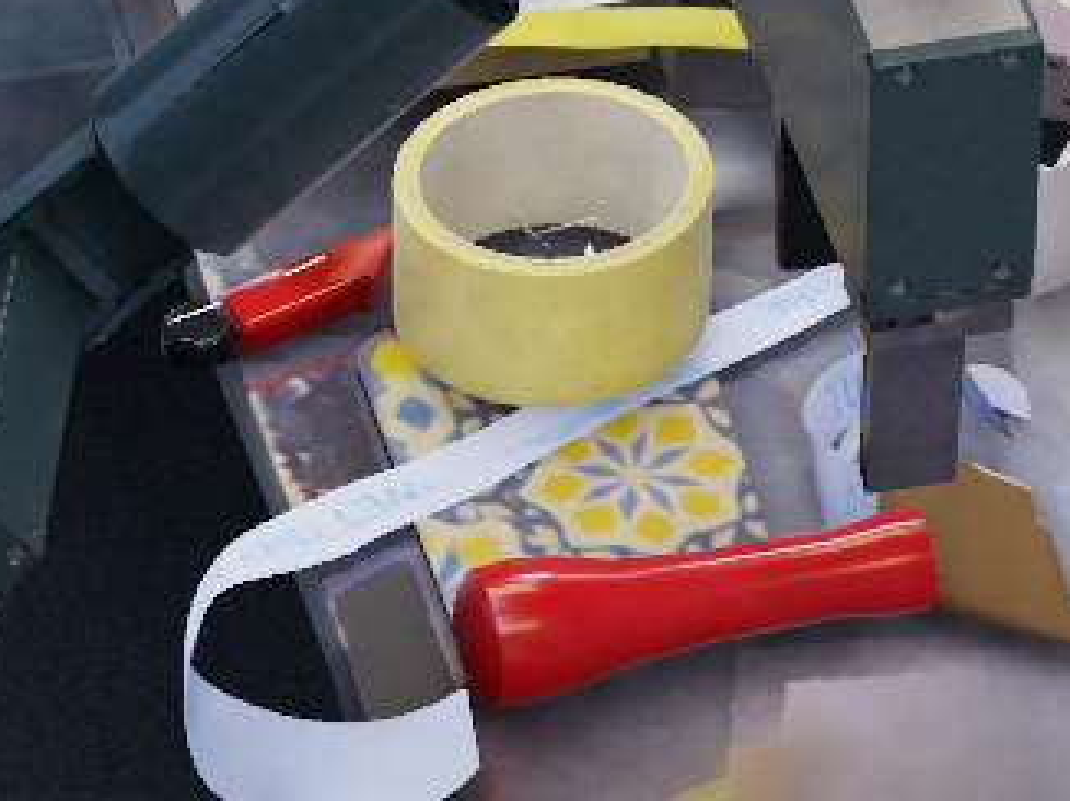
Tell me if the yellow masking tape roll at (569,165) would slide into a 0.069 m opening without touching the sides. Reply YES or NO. NO
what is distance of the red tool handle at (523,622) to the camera About 2.2 m
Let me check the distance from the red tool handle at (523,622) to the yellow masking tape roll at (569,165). About 0.2 m
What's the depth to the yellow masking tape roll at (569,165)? About 2.4 m
